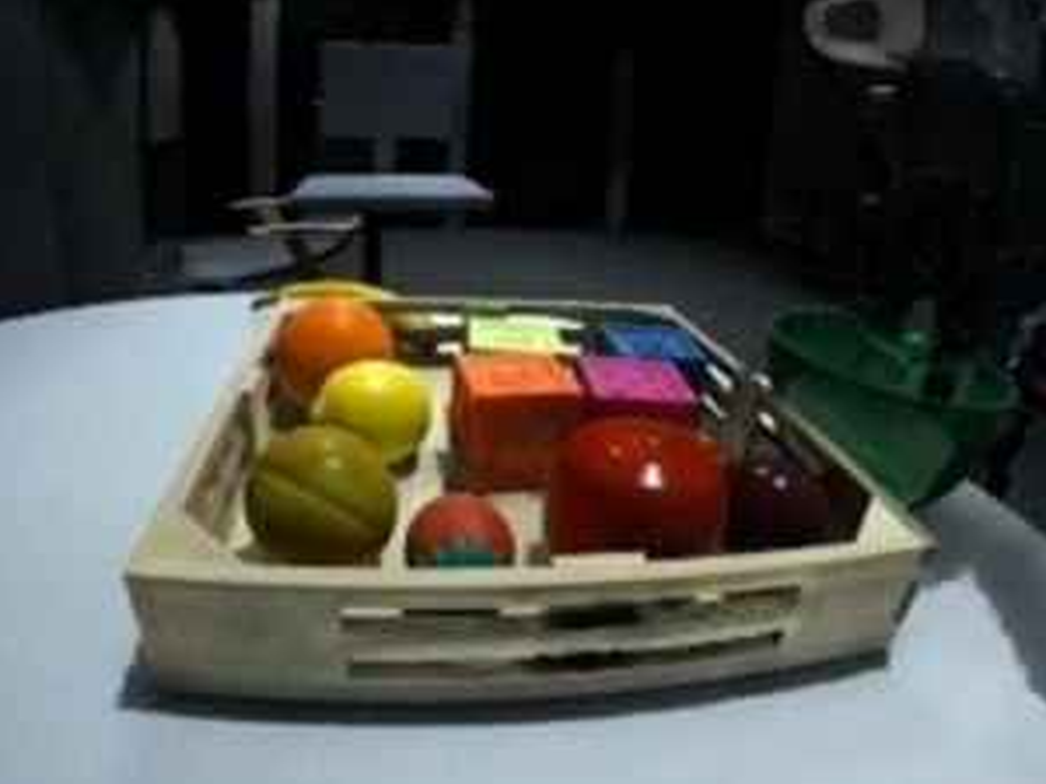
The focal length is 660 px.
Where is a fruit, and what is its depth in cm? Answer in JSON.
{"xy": [330, 502], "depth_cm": 22.7}
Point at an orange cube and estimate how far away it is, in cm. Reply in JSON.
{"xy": [491, 449], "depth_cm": 31.1}
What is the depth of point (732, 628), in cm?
19.7
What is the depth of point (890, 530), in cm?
20.3
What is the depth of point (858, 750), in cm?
17.1
